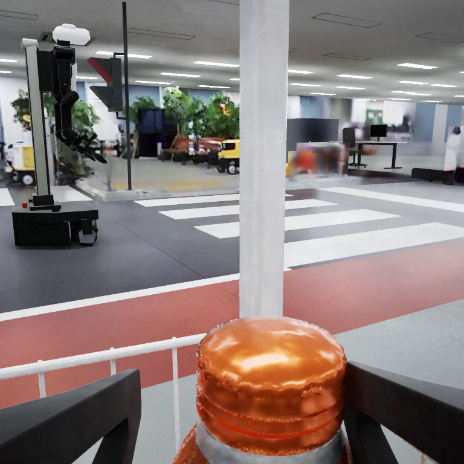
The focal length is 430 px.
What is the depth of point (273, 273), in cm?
18.7
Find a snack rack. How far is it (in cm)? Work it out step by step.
Pixel: (264, 72)
Endpoints: (239, 159), (285, 159)
Size in pixels = 285 − 239 = 46 px
Real size ≈ 1.9 cm
Distance = focal length × real size ÷ size in pixels = 430 × 1.9 ÷ 46 = 17.8 cm
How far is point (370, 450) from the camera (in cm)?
10.0
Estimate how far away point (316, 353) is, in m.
0.102
